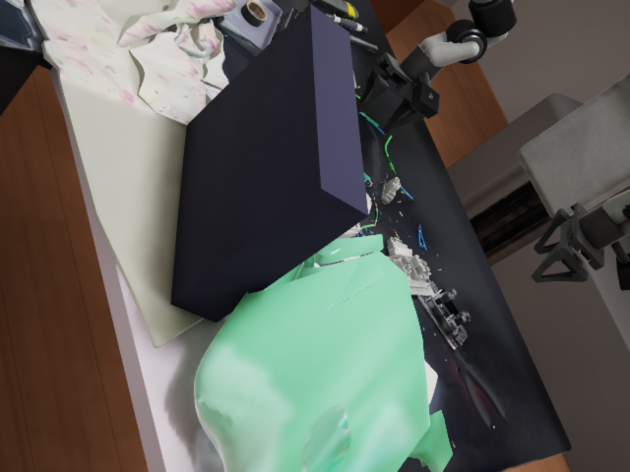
which farther the dark box at 296,152 vs the tape roll at 249,4 = the tape roll
deeper of the spot at 596,416 and the grey connector block at 386,193 = the spot at 596,416
the spot at 201,88 range from camera = 112.2 cm
the spot at 481,457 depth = 117.8 cm
the tape roll at 249,4 to the grey connector block at 386,193 straight line = 40.9 cm
